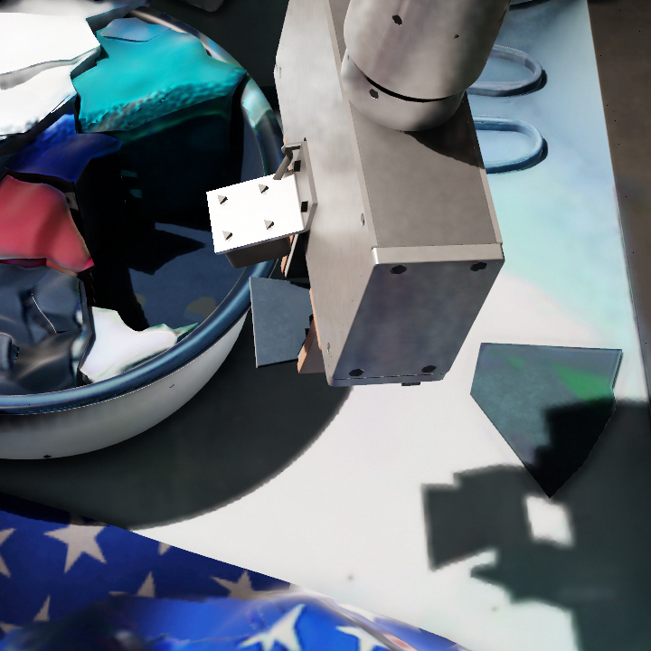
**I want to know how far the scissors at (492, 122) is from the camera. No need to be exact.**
Approx. 90 centimeters.

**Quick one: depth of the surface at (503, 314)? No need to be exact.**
Approx. 84 centimeters.

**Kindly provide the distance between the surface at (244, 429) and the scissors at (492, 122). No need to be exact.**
Approx. 24 centimeters.

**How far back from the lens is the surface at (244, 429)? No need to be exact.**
Approx. 80 centimeters.

